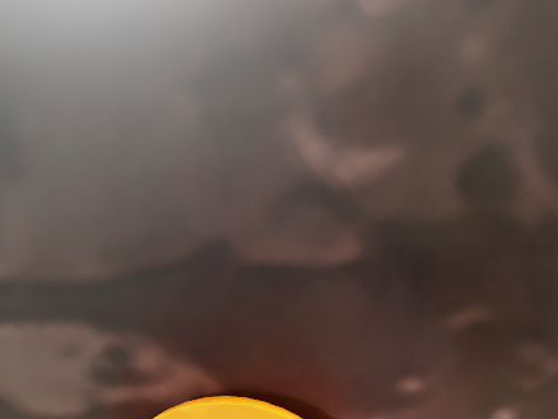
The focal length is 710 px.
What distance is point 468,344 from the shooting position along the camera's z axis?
11.6cm

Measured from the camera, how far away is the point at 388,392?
0.389 feet

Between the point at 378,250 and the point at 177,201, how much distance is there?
0.032 meters

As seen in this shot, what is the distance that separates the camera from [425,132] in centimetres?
10.6

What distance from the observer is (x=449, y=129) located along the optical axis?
0.106 meters

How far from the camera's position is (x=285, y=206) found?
0.109 m

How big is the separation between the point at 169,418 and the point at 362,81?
0.058 m

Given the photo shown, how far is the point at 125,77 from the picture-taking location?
4.07 inches

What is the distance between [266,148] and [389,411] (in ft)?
0.164

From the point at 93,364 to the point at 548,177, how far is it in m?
0.078

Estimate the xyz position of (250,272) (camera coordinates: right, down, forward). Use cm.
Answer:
(-0.4, 1.0, 11.2)

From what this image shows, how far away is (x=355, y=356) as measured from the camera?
11.6 centimetres

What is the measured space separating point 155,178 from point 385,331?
45mm

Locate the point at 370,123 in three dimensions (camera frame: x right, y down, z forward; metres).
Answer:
(0.014, -0.013, 0.106)

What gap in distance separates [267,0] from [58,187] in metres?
0.042

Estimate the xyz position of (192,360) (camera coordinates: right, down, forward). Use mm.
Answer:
(-14, 25, 116)

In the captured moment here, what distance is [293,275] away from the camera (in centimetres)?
11.2

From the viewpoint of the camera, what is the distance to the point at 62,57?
4.04 inches
